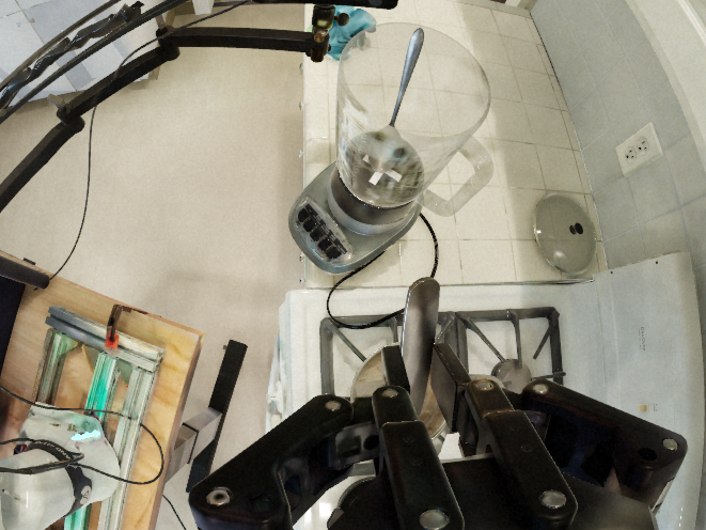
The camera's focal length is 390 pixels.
Q: how much further back is the blender near (307, 219) compared to the metal spoon near (414, 53)
(in mm) Digits only.
A: 214
Q: Tell me how far into the scene the glass pot lid near (576, 246) sits, measured from the camera. (in mm) Digits only.
A: 687
Q: which one closer to camera, the burner grate near (325, 349) or the point at (638, 492)?
A: point at (638, 492)
